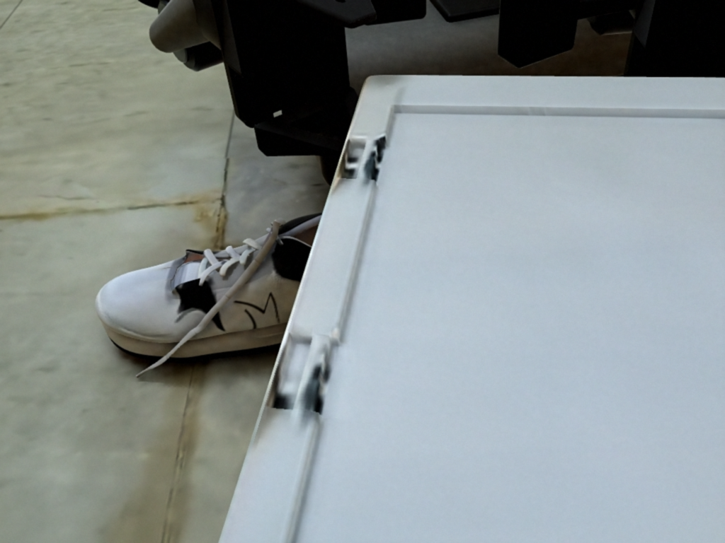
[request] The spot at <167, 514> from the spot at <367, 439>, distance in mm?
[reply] They're about 399 millimetres apart.
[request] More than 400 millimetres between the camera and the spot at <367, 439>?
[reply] no
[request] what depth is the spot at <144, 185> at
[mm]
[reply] Around 834 millimetres.
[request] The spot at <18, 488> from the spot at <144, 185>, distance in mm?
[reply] Approximately 399 millimetres.
